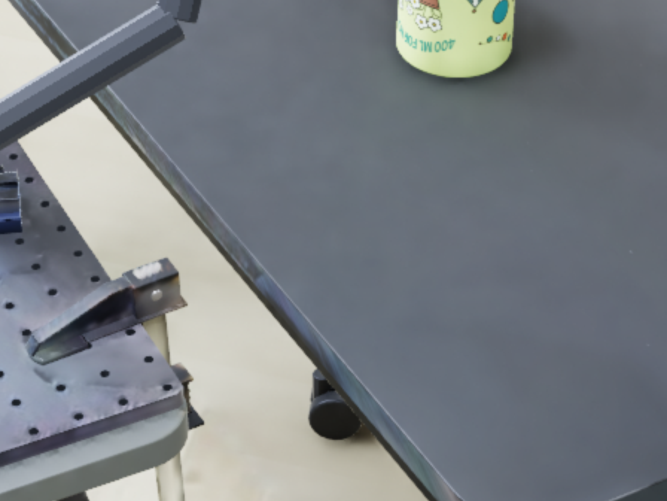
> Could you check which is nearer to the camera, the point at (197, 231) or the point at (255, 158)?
the point at (255, 158)
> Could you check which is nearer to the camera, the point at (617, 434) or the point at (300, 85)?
the point at (617, 434)
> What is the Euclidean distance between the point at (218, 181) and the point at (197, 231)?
1.14 meters
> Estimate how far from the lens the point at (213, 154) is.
2.08 meters
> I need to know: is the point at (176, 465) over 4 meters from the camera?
no
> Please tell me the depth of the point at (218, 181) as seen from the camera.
2.05 meters
